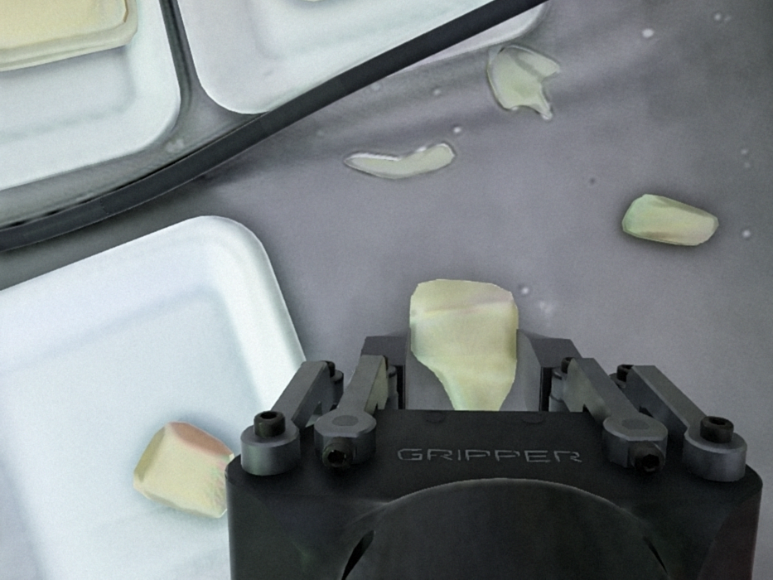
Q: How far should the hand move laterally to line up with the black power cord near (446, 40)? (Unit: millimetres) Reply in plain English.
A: Looks like 6 mm left.
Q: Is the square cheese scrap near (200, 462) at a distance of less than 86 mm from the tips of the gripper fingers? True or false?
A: False
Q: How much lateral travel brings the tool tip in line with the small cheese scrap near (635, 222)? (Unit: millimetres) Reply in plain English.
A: Best guess: 71 mm right.
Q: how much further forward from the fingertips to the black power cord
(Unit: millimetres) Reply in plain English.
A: Estimated 32 mm.
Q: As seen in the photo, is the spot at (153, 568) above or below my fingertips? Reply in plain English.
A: The spot at (153, 568) appears below the fingertips in the photo.
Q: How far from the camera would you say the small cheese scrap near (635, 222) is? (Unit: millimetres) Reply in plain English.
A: I'd say 275 mm.
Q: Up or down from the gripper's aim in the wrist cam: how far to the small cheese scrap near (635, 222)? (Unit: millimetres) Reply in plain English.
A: I'd say 31 mm up.
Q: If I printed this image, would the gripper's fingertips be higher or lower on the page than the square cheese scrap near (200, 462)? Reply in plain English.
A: In the image, the gripper's fingertips appear higher than the square cheese scrap near (200, 462).
